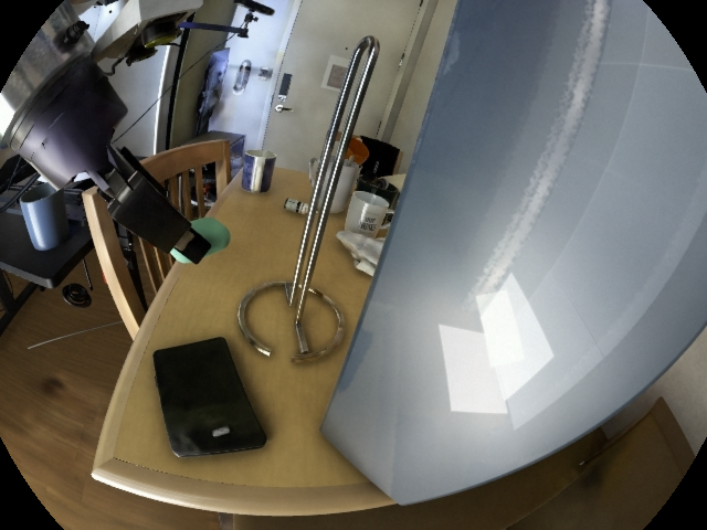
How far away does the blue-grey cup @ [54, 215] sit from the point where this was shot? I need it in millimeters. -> 226 mm
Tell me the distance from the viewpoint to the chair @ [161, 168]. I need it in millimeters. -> 422 mm
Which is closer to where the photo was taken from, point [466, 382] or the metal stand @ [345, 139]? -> point [466, 382]
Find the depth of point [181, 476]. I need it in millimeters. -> 137 mm
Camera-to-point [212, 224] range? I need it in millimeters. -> 225 mm
